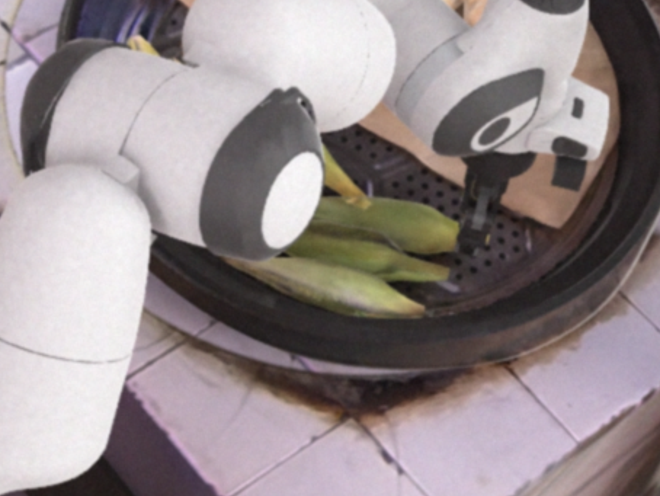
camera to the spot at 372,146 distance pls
roughly 2.16 meters
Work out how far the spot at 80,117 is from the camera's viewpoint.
roughly 1.42 meters
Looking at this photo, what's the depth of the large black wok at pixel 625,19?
roughly 2.24 meters
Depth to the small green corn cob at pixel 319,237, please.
roughly 2.04 meters
